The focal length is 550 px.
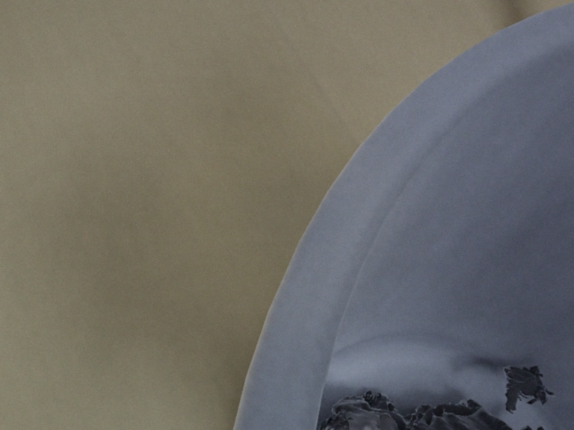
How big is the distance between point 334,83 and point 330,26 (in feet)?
0.202

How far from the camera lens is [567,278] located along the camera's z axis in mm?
230

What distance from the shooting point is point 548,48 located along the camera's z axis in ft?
0.340

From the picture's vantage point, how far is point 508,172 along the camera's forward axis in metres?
0.158

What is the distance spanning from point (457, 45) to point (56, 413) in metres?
0.412

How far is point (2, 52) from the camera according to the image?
407mm

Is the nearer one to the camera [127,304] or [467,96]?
[467,96]

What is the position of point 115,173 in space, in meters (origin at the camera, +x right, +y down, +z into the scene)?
(-0.116, -0.028, 0.375)

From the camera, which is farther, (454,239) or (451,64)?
(454,239)

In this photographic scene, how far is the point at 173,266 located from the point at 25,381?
0.105 meters

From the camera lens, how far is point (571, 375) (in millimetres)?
279

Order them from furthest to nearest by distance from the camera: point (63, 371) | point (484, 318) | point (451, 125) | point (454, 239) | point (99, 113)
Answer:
point (99, 113)
point (63, 371)
point (484, 318)
point (454, 239)
point (451, 125)

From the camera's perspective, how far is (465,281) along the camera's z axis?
0.245 meters

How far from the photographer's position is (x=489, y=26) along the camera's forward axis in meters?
0.491

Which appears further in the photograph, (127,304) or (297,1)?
(297,1)

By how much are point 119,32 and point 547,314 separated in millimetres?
359

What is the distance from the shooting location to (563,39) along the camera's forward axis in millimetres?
105

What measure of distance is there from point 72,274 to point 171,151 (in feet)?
0.354

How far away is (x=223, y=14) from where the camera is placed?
45.4 cm

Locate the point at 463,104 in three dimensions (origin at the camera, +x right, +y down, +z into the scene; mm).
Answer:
(30, -19, 94)

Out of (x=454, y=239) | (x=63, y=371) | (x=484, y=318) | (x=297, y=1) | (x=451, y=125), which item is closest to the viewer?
(x=451, y=125)

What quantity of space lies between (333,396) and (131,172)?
19.8 centimetres

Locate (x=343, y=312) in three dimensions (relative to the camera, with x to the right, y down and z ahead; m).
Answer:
(0.008, 0.014, 0.077)
